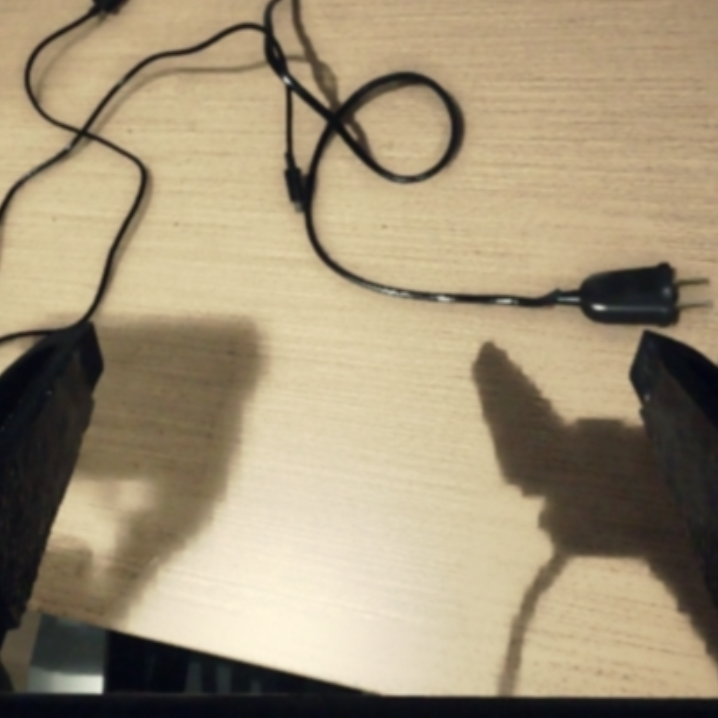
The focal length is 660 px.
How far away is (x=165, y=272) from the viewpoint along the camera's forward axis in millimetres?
349

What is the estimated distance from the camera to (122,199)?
1.204 feet

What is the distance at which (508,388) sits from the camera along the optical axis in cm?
29.9

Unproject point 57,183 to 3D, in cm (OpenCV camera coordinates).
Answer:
(-17.7, -10.3, 37.9)

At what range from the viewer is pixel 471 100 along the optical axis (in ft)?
1.112

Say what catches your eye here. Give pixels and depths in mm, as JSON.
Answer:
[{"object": "black power plug", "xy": [627, 304], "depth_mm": 283}]

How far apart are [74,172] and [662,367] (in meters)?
0.361

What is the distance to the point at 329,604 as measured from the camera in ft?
0.954

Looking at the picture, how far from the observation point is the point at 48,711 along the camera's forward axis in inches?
1.95

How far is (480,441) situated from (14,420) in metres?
0.228

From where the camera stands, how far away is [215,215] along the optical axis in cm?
35.2

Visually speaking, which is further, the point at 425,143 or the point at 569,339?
the point at 425,143

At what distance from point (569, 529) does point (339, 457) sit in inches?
4.11

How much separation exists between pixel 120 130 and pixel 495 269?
23.5 cm

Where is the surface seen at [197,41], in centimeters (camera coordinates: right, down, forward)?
(-9.7, -19.0, 38.5)

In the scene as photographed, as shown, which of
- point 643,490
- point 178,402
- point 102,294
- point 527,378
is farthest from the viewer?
point 102,294

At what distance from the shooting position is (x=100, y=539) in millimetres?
319

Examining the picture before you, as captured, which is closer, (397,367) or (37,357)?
(37,357)
